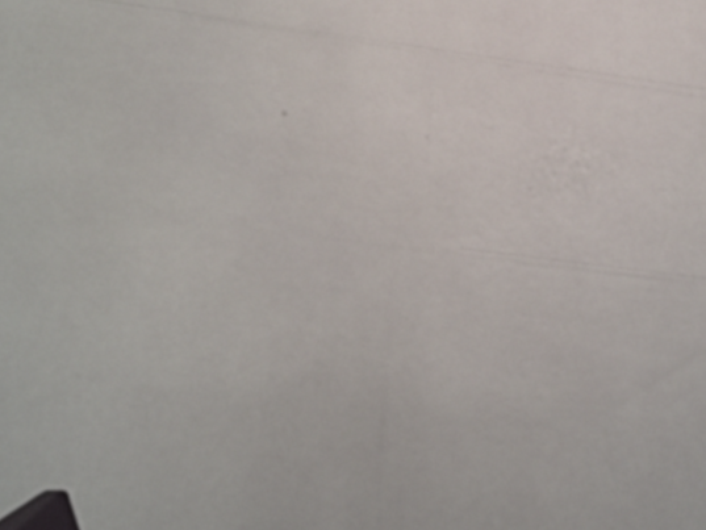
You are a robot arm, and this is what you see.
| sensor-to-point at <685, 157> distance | 30.1 cm |
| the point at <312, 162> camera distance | 28.4 cm |
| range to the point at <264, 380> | 24.5 cm |
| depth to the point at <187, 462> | 23.1 cm |
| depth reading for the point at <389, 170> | 28.6 cm |
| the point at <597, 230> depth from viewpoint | 28.1 cm |
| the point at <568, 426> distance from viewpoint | 24.5 cm |
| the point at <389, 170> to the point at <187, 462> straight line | 12.6 cm |
